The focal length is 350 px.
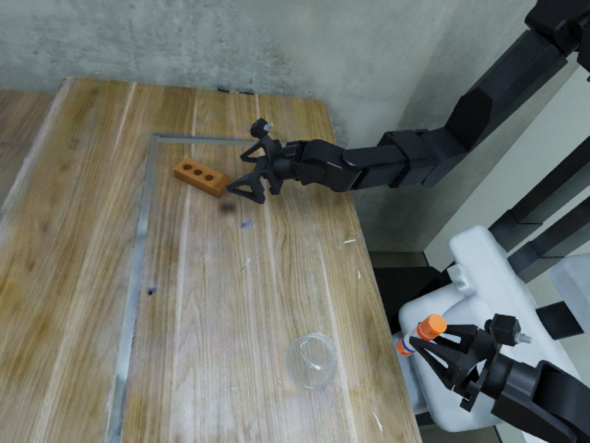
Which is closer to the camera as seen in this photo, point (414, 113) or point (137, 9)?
point (137, 9)

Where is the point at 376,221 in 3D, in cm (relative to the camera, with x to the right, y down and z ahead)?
(39.1, -0.2, 167.2)

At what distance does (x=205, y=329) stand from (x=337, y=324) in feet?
0.80

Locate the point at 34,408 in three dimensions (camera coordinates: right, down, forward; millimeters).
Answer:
(-369, 264, 494)

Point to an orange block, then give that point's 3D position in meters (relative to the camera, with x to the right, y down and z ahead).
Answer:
(189, 169), at (-0.244, -0.120, 0.807)

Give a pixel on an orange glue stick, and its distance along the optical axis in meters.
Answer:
(405, 341), 0.527 meters

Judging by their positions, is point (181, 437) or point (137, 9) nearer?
point (181, 437)

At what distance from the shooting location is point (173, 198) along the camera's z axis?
76.4cm

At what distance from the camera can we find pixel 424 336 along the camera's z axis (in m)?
0.48

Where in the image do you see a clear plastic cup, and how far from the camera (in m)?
(316,368), 0.543 m

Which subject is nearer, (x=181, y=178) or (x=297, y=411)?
(x=297, y=411)

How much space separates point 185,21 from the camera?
0.89 meters

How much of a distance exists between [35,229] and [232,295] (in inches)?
15.48

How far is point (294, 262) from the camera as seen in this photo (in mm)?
724

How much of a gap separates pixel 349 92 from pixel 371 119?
0.464ft

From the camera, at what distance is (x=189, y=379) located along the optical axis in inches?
21.81

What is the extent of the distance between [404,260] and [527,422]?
152.0 cm

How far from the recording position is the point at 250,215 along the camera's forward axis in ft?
2.55

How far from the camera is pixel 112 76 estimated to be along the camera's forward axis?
38.43 inches

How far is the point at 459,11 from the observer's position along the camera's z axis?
37.39 inches
